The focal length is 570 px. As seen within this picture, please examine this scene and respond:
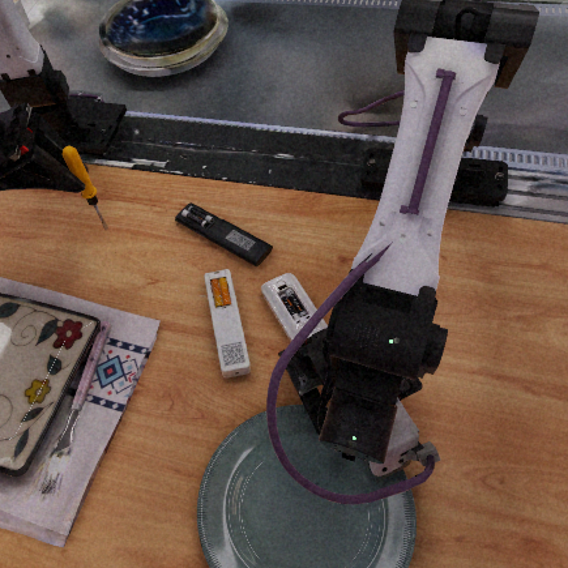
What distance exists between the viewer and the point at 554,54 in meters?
1.01

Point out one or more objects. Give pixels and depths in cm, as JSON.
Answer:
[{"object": "white remote control", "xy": [284, 282], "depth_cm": 74.5}, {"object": "cream square plate", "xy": [24, 357], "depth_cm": 70.5}]

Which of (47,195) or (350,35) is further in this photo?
(350,35)

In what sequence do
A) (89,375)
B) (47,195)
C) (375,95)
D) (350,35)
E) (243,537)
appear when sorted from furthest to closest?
(350,35), (375,95), (47,195), (89,375), (243,537)

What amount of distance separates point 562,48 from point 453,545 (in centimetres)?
84.3

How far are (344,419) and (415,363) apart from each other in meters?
0.09

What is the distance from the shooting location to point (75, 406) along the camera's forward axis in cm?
66.6

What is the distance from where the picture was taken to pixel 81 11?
1176 millimetres

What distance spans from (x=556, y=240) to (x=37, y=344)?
70.0 centimetres

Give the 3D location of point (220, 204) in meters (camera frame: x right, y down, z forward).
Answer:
(-0.098, -0.120, 0.857)

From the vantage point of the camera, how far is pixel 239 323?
713 millimetres

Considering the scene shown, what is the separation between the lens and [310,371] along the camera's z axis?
0.61 meters

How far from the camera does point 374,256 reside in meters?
0.42

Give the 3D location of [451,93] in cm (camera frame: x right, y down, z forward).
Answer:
(11.5, -13.2, 40.8)

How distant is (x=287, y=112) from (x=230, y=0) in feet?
1.24

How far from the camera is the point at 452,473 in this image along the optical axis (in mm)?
626

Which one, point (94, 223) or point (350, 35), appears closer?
point (94, 223)

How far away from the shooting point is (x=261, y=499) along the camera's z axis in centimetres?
60.7
